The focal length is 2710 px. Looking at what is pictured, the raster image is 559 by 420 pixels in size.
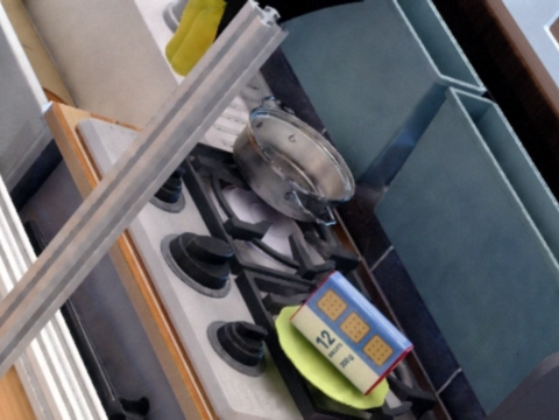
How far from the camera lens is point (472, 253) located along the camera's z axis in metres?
1.959

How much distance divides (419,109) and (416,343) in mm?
175

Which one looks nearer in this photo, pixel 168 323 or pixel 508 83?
pixel 168 323

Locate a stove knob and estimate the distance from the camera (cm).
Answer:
(189,256), 186.6 cm

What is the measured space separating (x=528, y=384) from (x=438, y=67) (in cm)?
32.7

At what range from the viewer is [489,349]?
1.931m

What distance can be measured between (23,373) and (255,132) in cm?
42.6

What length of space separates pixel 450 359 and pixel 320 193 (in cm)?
16.2

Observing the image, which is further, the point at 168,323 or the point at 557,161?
the point at 557,161

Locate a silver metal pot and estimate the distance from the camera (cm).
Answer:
(308, 186), 204.9 cm

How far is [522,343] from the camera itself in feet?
6.256

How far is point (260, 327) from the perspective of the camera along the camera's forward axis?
183.5cm

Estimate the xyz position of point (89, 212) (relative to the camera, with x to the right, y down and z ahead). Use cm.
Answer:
(-10.4, 0.2, 148.2)

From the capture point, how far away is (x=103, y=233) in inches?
58.43

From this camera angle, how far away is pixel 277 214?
2.014 meters

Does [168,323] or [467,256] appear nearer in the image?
[168,323]

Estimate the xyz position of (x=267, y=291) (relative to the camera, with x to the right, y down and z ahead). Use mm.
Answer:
(-9, 58, 1926)

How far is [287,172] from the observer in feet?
6.704

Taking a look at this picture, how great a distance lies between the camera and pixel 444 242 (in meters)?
1.984
